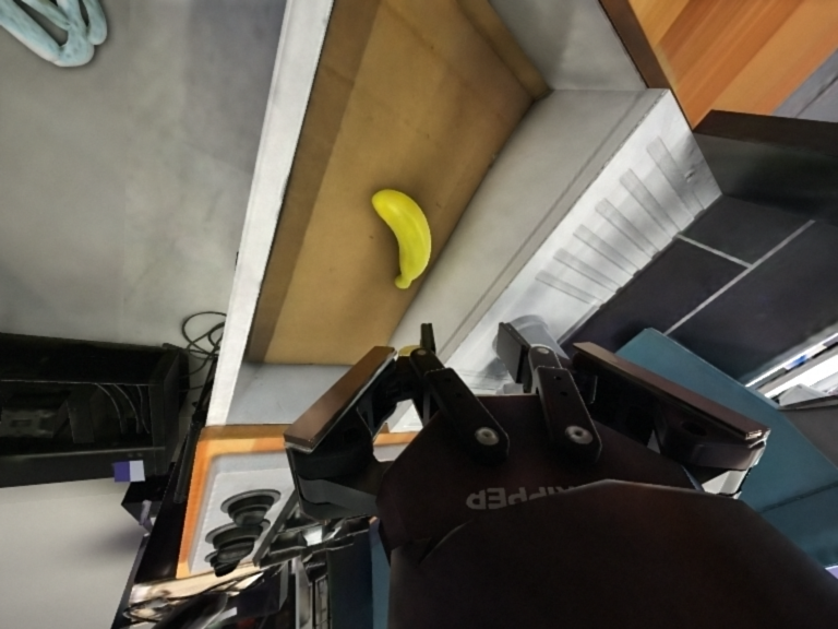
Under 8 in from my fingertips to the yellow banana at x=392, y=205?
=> yep
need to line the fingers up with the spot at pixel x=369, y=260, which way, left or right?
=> left
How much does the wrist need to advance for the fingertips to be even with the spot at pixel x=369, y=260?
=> 9.0 cm
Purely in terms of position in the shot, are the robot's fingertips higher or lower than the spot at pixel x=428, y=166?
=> lower
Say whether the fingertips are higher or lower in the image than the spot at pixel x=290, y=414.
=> higher
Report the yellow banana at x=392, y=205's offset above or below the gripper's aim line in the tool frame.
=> 7.9 cm up
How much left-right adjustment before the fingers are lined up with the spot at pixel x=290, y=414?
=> 14.8 cm left
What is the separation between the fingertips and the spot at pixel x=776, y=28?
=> 21.2 cm
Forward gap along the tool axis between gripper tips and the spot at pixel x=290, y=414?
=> 4.1 cm
